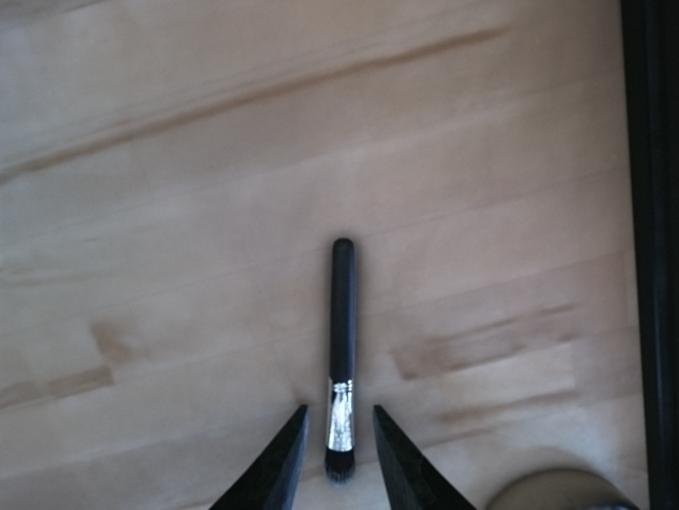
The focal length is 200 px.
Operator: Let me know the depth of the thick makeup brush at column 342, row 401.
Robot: 10.3cm
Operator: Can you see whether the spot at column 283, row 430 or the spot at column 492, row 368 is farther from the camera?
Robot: the spot at column 492, row 368
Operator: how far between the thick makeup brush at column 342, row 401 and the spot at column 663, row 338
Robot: 17.4cm
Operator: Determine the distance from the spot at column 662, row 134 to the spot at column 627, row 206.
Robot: 3.2cm
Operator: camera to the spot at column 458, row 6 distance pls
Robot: 9.1cm
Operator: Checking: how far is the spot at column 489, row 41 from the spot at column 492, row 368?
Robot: 16.7cm
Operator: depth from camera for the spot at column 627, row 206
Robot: 10.4cm
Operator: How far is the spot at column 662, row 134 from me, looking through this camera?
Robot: 9.1cm
